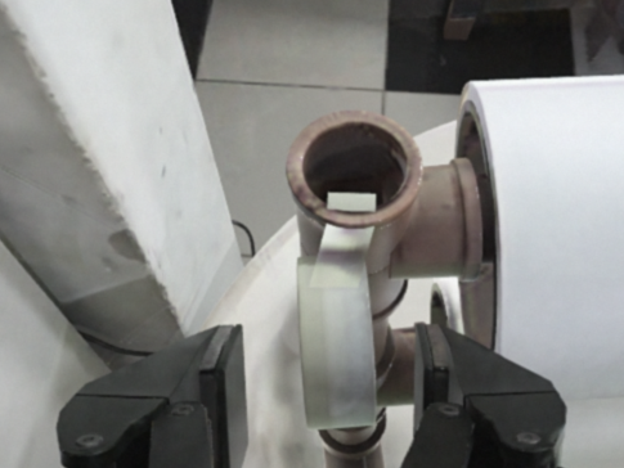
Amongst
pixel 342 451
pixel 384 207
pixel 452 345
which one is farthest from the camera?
pixel 342 451

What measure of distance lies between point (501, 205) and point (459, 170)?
0.014 m

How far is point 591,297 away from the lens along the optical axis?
0.663ft

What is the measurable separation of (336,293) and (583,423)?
0.164 metres

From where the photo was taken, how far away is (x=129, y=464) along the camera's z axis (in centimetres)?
12.0

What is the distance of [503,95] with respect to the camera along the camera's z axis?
0.730 ft

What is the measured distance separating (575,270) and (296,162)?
0.075 meters

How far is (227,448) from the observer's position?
0.150m

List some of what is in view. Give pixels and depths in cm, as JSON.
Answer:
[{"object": "clear tape roll", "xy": [333, 372], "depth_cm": 17.8}]

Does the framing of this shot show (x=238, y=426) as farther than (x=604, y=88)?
No

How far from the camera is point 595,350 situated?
0.686 feet

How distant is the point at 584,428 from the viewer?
0.301 metres

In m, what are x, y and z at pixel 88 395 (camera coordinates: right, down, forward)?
(-0.034, 0.024, 0.126)

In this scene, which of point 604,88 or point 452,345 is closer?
point 452,345

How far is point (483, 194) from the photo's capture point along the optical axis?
20.7 cm

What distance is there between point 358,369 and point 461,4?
1.576 meters

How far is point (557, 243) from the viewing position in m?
0.200

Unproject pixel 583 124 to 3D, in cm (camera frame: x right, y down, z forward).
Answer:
(7.2, -2.9, 21.0)
